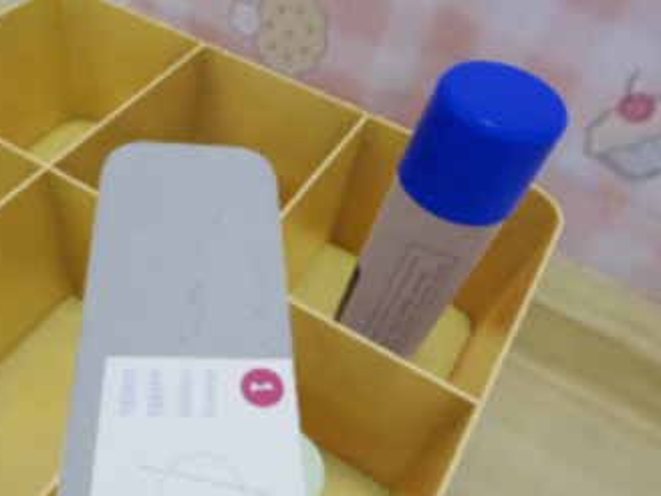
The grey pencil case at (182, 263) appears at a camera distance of 13 cm.
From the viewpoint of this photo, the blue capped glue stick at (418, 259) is 22 cm away.
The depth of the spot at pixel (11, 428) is 23 cm.
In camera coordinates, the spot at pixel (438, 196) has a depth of 20 cm.
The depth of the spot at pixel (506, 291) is 29 cm.
